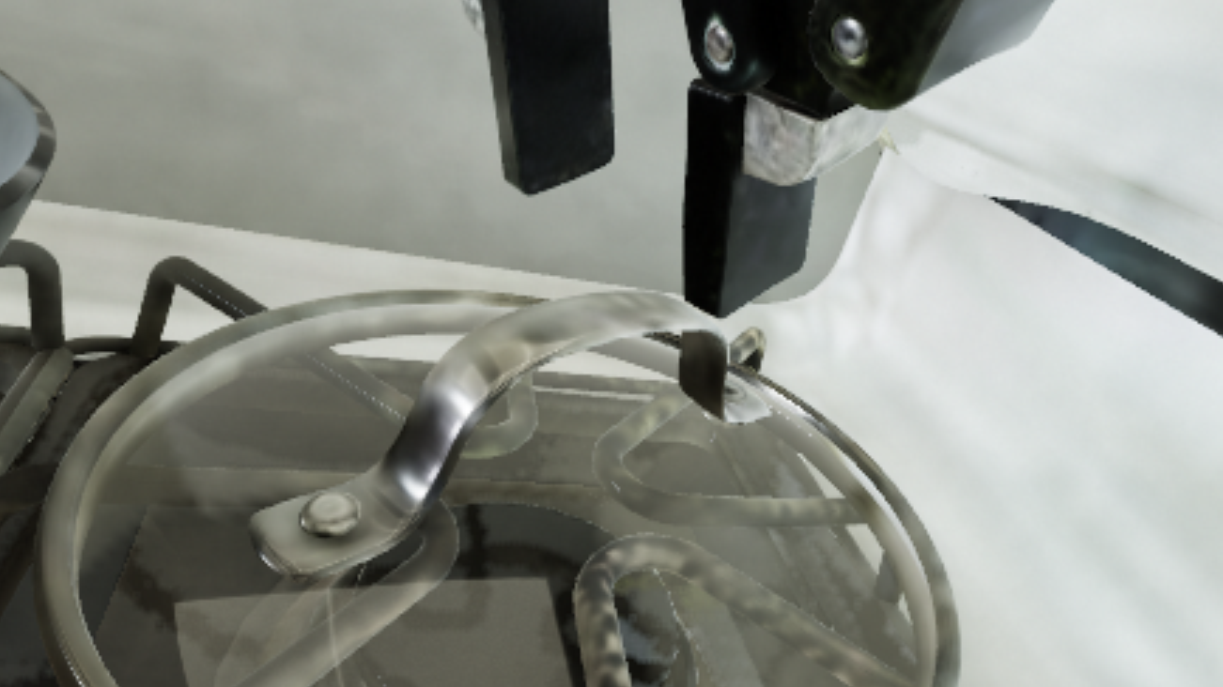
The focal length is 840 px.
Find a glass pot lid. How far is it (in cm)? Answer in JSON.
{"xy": [283, 606], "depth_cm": 12.0}
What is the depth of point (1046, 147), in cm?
25.4
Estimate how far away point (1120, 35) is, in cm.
24.7
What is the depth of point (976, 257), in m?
0.335
